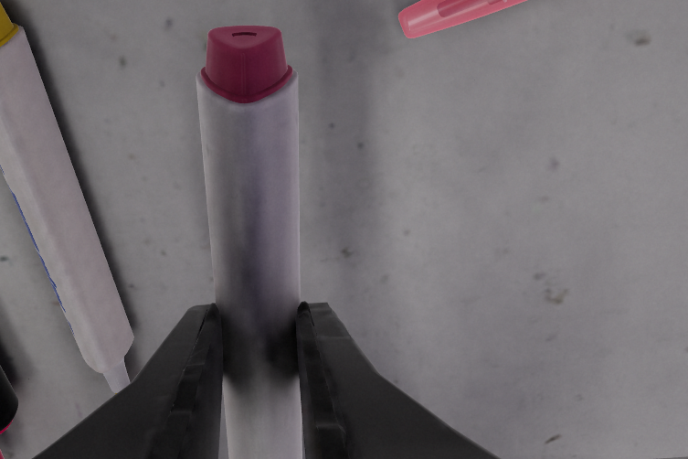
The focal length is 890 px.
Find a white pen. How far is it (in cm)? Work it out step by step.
Location: (257, 414)
Edge pixels: (210, 243), (299, 241)
Apparent span = sqrt((299 - 210)^2 + (243 - 241)^2) = 89 px
True span: about 1.4 cm
Distance = focal length * true span / apparent span = 890 * 1.4 / 89 = 14.0 cm
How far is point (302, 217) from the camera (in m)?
0.208
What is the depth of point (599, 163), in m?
0.209
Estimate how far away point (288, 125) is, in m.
0.125
